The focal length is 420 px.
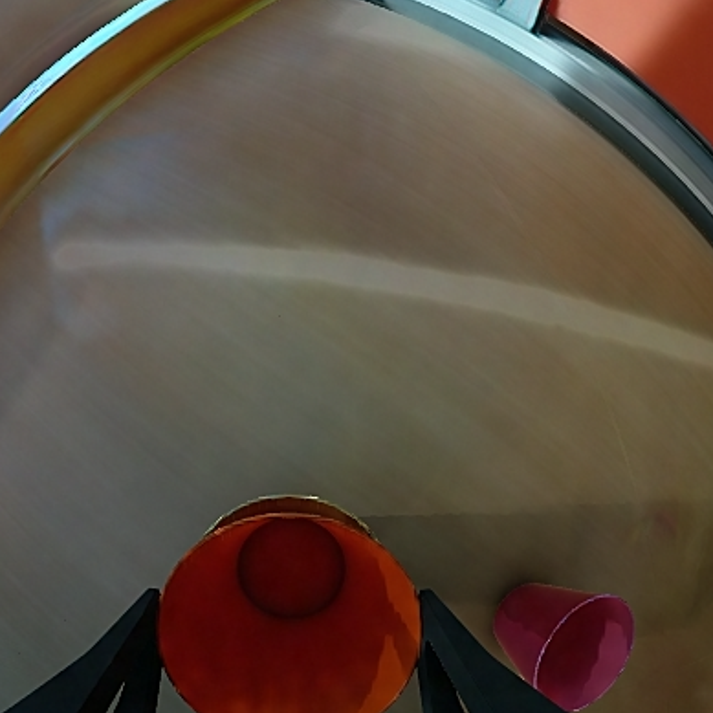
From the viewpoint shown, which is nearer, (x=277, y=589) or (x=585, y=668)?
(x=277, y=589)

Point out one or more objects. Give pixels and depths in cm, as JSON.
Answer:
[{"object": "pink plastic cup", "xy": [563, 640], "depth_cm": 22.8}, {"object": "orange-red plastic cup", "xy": [274, 594], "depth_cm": 16.8}]

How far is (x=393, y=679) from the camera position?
0.330 feet

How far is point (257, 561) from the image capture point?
171 millimetres

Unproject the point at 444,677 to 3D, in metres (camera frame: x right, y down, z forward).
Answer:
(0.028, 0.086, 0.090)

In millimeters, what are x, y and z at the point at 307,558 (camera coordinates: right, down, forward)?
(-21, 91, 174)

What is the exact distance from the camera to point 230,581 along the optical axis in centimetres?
15.6

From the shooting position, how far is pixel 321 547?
0.579 feet

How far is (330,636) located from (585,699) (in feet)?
0.592

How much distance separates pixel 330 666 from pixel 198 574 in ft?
0.202

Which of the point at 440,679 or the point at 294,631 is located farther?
the point at 294,631

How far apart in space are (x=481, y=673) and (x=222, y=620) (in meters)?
0.108

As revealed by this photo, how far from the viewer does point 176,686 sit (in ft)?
0.280

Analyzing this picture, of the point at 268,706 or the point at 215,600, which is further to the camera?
the point at 215,600

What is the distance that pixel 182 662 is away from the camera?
0.310 ft

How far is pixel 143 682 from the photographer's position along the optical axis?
77mm

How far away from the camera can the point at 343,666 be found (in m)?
0.122

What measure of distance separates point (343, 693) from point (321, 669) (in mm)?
20
